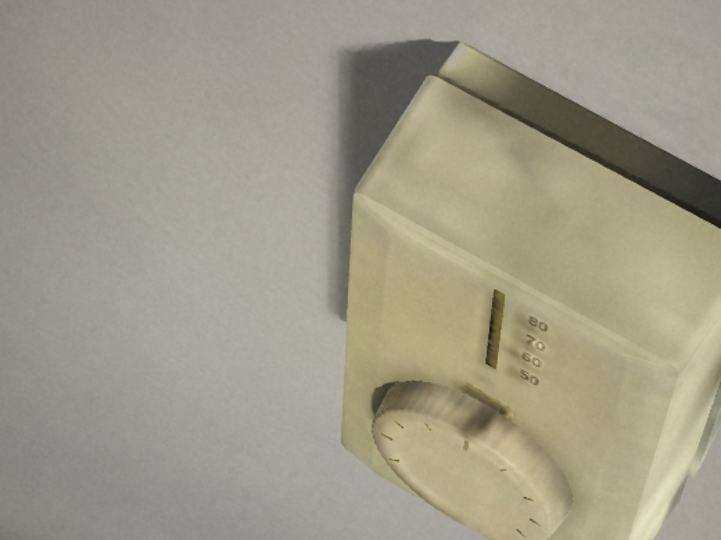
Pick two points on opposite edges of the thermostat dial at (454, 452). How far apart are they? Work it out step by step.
True span ≈ 4.4 cm
Edge pixels: (381, 403), (561, 523)
Apparent span = √((561 − 381)² + (523 − 403)²) = 216 px
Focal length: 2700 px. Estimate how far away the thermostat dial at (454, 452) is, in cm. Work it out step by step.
Distance = focal length × true span ÷ apparent span = 2700 × 4.4 ÷ 216 = 55.0 cm
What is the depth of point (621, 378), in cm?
49.2
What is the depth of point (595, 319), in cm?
48.5
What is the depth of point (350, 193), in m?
0.586
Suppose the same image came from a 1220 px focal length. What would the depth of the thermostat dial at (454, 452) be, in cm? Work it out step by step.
Distance = focal length × true span ÷ apparent span = 1220 × 4.4 ÷ 216 = 24.9 cm
